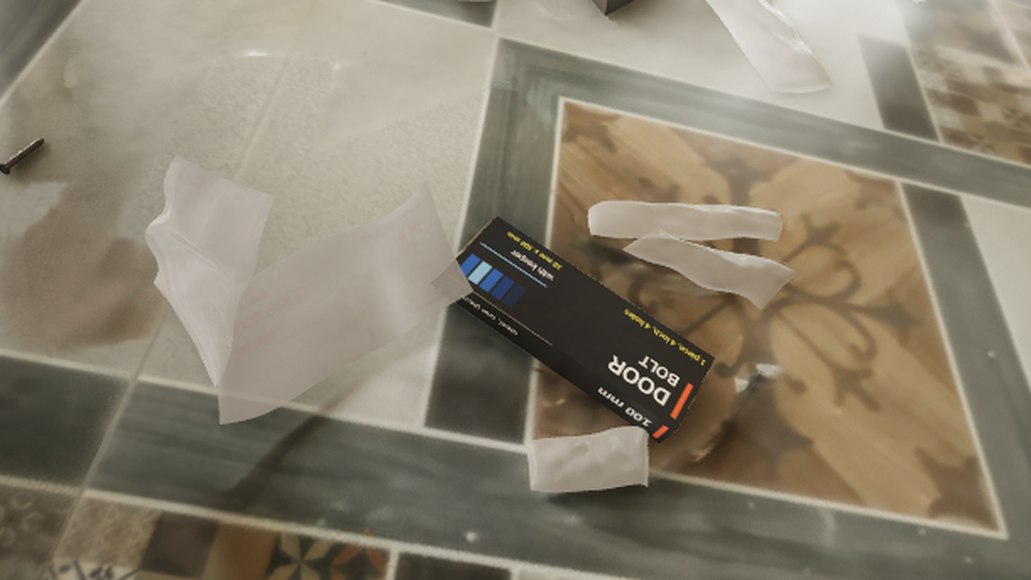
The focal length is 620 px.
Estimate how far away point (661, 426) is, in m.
0.289
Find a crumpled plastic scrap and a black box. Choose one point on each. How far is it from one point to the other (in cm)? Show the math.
Crumpled plastic scrap: at (550, 465), depth ≈ 27.5 cm
Black box: at (654, 364), depth ≈ 29.9 cm
Offset across the image ≈ 6.8 cm
Depth offset = 29.9 − 27.5 = 2.4 cm
Straight-line distance = √(offset across the image² + depth offset²) = √(6.8² + 2.4²) = 7.2 cm
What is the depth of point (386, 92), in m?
0.389
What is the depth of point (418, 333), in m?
0.306
